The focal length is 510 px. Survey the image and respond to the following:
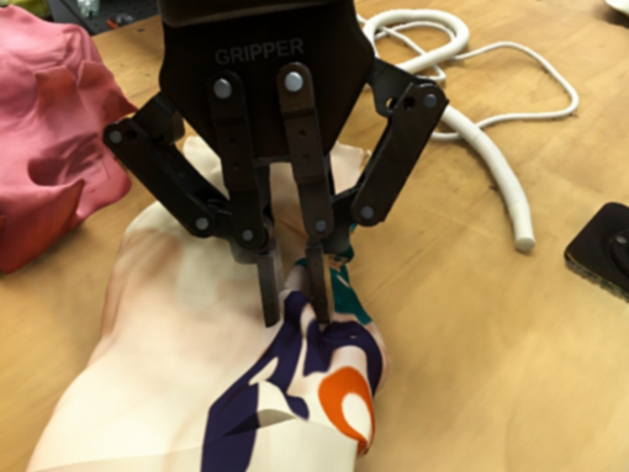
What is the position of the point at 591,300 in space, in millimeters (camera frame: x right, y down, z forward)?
(166, 38, 315)

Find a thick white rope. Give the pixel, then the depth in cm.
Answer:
[527,238], 33.1 cm

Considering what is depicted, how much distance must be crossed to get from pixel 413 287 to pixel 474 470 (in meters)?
0.11

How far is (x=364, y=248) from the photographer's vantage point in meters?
0.34

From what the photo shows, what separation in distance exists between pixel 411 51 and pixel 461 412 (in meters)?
0.39

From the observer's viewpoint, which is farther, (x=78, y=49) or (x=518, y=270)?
(x=78, y=49)

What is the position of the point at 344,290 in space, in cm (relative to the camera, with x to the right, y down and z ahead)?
(1.4, 2.6, 24.5)

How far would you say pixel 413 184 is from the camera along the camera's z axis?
385 mm

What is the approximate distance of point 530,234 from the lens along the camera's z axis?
0.33m

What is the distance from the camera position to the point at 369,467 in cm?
24.5

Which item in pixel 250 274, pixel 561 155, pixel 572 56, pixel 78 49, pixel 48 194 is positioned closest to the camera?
pixel 250 274

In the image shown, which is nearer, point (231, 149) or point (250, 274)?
point (231, 149)

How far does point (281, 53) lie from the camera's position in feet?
0.59

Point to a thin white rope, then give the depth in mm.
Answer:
(501, 118), 440 mm

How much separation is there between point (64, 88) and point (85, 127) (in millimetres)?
29

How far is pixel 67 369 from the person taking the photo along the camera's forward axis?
0.903 ft

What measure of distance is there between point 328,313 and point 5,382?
182mm

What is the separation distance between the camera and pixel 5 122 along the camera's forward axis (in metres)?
0.35

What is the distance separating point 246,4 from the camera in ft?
0.51
